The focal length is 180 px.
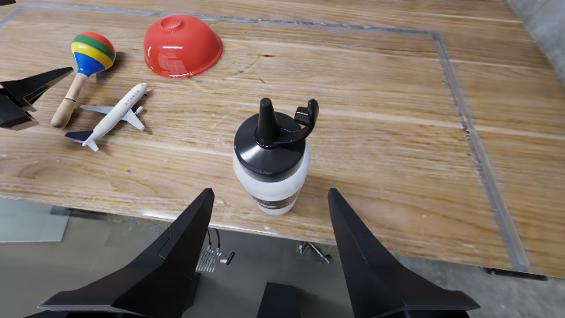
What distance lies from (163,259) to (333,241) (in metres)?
0.21

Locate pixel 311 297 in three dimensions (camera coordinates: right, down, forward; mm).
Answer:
(145, 717, 929)

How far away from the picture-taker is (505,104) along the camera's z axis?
13.30 inches

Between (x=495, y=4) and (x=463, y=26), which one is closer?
(x=463, y=26)

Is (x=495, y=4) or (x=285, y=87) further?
(x=495, y=4)

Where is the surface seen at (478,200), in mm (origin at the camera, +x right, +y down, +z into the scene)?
(288, 60, 265)

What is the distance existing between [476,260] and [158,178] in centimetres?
45.5

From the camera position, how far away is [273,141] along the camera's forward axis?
0.341ft

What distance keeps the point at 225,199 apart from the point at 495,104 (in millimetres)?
518

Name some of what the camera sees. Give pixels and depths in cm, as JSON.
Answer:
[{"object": "red bowl", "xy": [187, 54], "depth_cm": 33.4}, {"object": "colorful maraca", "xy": [90, 53], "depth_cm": 31.9}, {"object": "white bottle", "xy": [278, 196], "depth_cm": 13.3}, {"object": "white toy airplane", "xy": [129, 99], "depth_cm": 30.5}]

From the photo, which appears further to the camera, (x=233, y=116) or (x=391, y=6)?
(x=391, y=6)

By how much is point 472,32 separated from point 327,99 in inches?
16.60

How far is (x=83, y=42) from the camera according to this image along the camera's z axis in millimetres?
313

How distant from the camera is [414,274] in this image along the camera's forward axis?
0.08m

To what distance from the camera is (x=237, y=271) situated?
0.97 meters

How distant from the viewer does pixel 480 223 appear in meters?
0.25

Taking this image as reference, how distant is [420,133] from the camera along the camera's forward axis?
0.31 metres

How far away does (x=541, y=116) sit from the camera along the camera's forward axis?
0.33 meters
